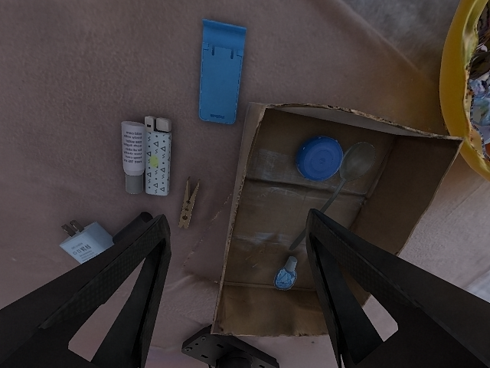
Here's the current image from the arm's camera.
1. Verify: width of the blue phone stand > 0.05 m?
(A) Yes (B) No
(B) No
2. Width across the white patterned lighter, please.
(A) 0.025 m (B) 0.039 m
(A) 0.025 m
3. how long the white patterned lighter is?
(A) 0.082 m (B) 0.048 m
(A) 0.082 m
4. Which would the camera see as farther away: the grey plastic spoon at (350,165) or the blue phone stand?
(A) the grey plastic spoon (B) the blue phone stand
(A) the grey plastic spoon
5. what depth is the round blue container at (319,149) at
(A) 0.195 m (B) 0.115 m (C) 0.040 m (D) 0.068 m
(A) 0.195 m
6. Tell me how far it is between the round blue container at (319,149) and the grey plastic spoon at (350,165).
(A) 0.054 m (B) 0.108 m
(A) 0.054 m
